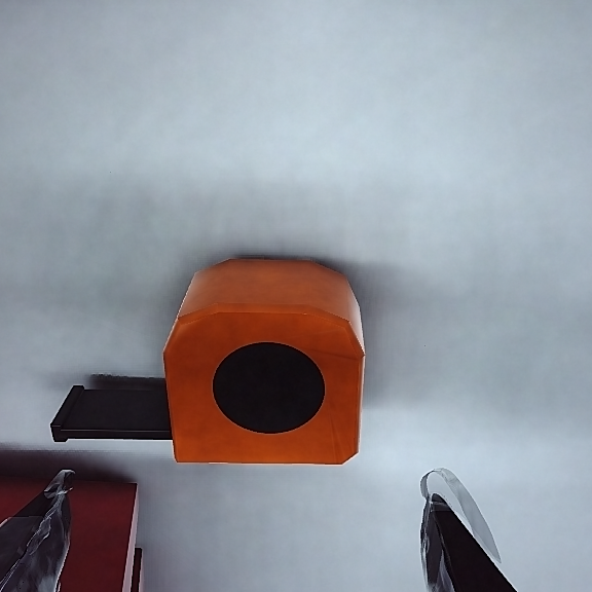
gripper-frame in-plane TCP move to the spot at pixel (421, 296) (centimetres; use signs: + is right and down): +3.9, -0.6
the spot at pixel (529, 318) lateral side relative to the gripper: right
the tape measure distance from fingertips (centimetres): 4.0
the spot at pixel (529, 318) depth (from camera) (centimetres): 16.8
